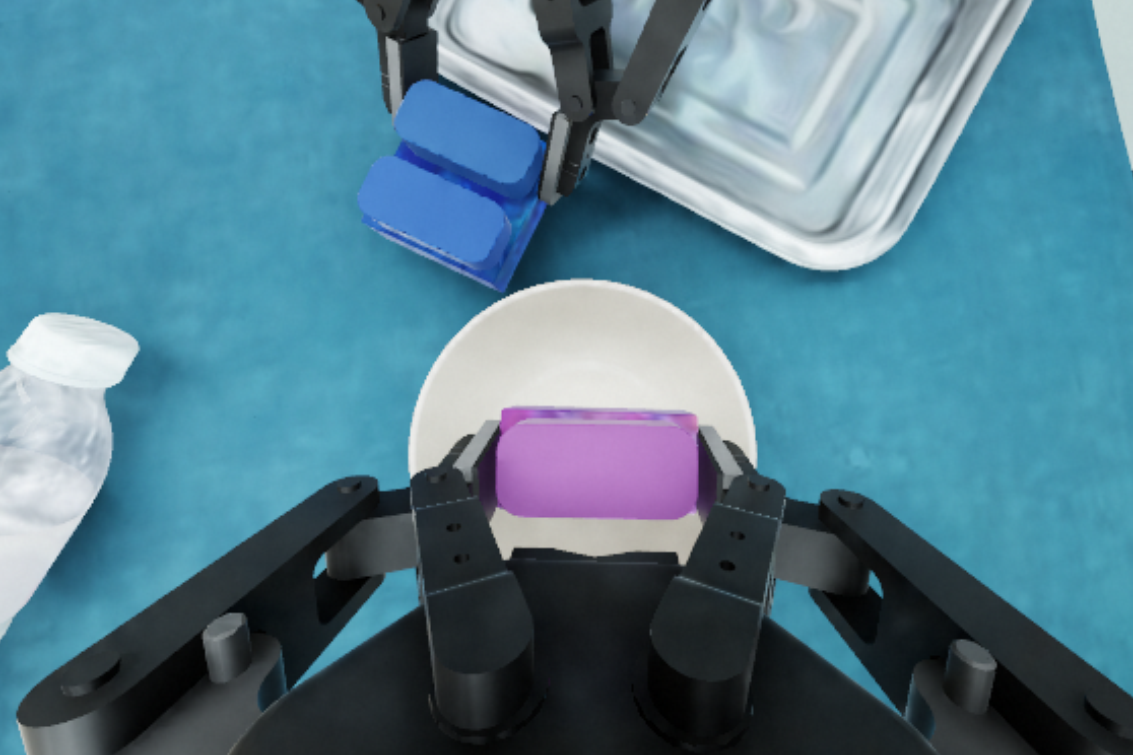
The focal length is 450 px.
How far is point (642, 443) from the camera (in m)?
0.125
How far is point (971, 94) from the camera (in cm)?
19.5
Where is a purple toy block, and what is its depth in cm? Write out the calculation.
Location: (604, 479)
Edges: (495, 462), (697, 462)
Size in pixels = 697 - 495 = 202 px
True size ≈ 5.6 cm
Distance from the camera = focal length × true size / size in pixels = 450 × 5.6 / 202 = 12.5 cm
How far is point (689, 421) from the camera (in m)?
0.140
